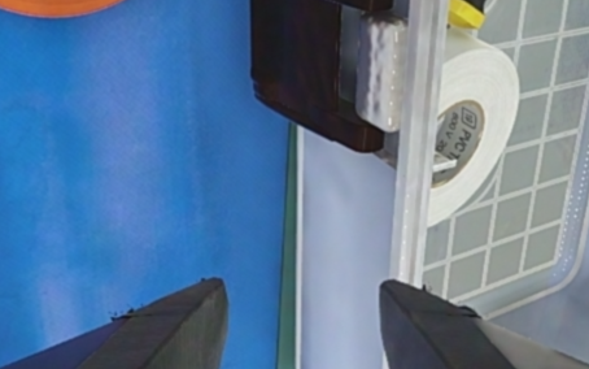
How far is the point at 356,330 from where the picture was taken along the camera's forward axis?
10.44 inches

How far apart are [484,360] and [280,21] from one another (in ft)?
0.485

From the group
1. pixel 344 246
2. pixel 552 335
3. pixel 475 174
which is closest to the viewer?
pixel 344 246

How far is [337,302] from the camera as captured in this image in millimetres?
272

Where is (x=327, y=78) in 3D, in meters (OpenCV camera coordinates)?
(0.009, -0.029, 0.221)

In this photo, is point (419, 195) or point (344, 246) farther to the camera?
point (344, 246)

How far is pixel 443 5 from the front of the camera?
0.625 ft

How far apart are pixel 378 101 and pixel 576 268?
8.97 inches

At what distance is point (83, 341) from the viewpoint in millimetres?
116

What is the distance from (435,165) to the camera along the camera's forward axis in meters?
0.228

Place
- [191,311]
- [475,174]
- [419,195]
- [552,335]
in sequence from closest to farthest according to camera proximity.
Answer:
[191,311] → [419,195] → [475,174] → [552,335]

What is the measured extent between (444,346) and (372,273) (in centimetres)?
13.6

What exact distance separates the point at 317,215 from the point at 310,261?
0.069 ft

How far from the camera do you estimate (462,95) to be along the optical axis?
0.890 ft

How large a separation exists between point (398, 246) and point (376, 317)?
39 millimetres

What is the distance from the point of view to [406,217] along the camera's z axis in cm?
21.6

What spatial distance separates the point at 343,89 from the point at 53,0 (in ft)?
0.277

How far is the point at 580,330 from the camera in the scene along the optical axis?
36.1 cm

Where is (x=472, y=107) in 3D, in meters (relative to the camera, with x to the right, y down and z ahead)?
(0.064, -0.028, 0.284)

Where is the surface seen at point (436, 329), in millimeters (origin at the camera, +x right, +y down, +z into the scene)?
(22, 22, 121)

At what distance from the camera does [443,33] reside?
0.194 meters
